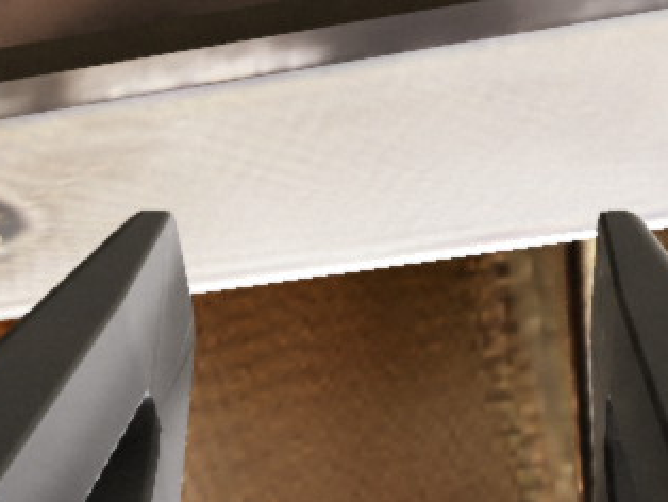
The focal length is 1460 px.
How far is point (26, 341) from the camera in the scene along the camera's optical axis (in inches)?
3.74

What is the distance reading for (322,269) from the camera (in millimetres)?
181

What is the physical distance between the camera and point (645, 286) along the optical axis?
9.9 centimetres

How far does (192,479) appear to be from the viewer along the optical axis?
0.50 meters

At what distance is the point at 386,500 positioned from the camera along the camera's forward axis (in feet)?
1.55

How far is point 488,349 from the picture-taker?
49.0 cm

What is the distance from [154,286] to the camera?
0.362 ft

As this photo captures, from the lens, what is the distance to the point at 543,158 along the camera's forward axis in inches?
6.23

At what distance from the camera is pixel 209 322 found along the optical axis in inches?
20.89

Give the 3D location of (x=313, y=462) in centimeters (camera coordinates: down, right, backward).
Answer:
(7.0, -0.6, -48.8)

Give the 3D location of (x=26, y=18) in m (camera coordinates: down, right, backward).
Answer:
(-0.034, -0.045, -0.217)

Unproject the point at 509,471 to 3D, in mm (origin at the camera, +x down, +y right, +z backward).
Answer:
(70, 56, -465)
